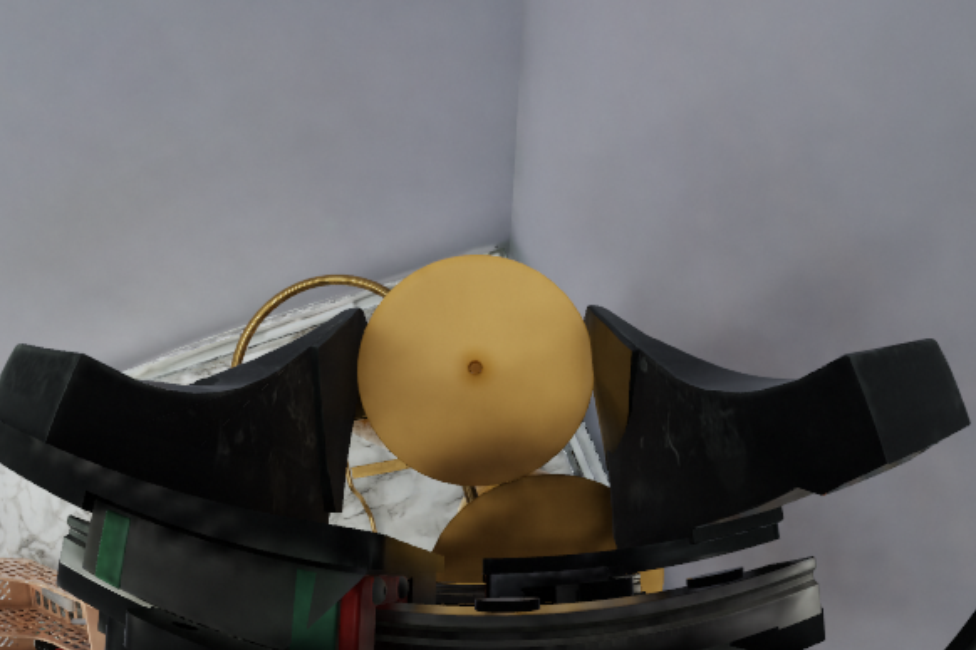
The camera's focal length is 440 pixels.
Q1. Is the target, the gold wine glass rack @ 353,282, left or right of where the fingers are?
A1. left

Q2. What's the along-axis gap between the gripper tips and the gold wine glass rack @ 353,282?
A2. 20 millimetres

